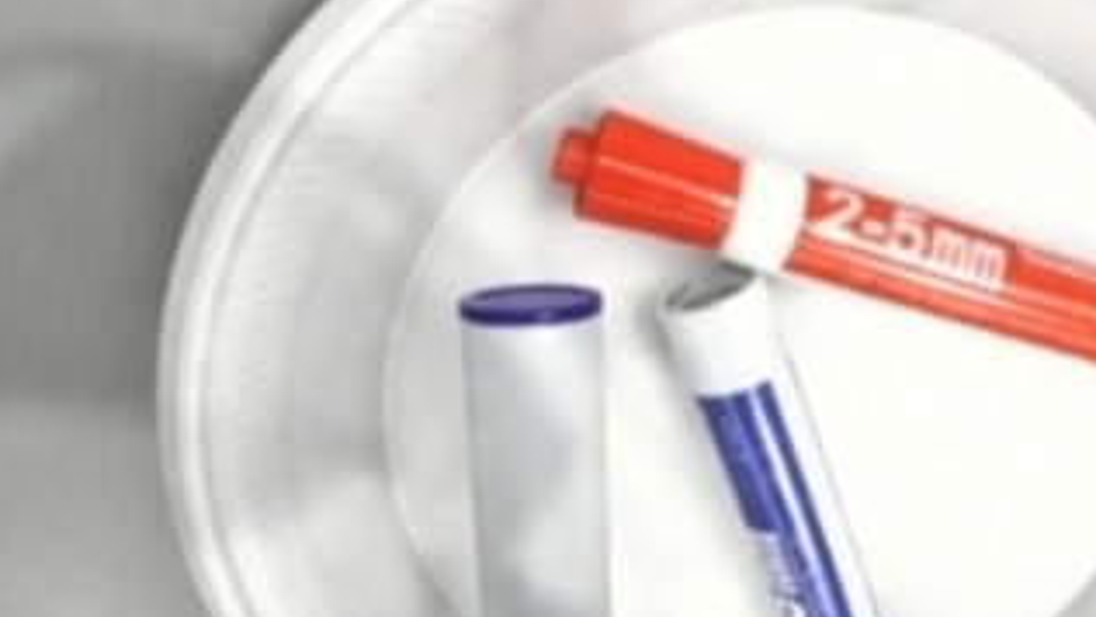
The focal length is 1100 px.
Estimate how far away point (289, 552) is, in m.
0.184
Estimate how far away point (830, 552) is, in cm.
18.0
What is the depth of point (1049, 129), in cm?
17.9
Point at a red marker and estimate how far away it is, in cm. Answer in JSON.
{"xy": [1011, 285], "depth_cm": 16.9}
